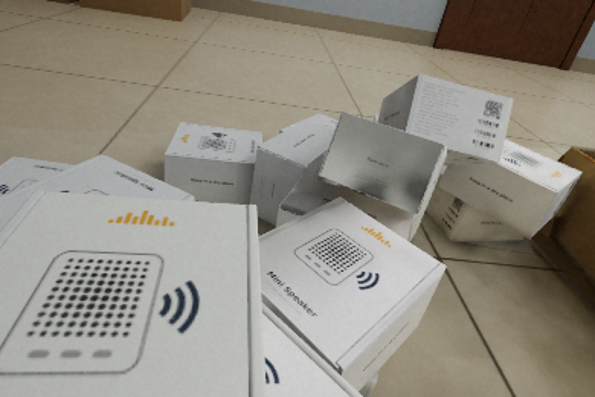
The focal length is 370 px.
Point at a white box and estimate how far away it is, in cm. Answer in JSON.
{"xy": [339, 310], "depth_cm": 28.2}
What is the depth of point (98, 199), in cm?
21.9
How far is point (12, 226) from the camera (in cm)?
18.9
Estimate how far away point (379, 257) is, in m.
0.342
